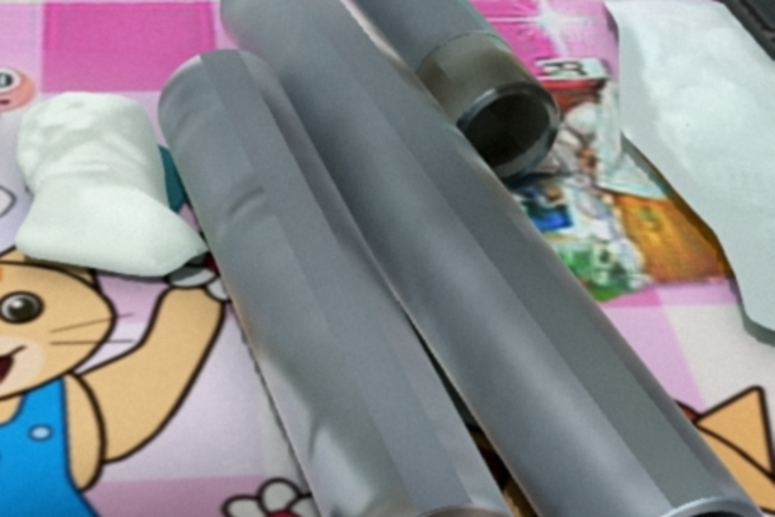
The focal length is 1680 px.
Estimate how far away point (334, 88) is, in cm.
33.0
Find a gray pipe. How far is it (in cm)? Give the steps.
Position in the image: (243, 172)
Edge pixels: (261, 372), (400, 303)
Span in pixels = sqrt((400 - 261)**2 + (372 - 303)**2) = 155 px
True span ~ 2.6 cm
Distance = focal length * true span / span in pixels = 1680 * 2.6 / 155 = 28.2 cm
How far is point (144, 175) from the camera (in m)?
0.332
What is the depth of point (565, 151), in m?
0.364
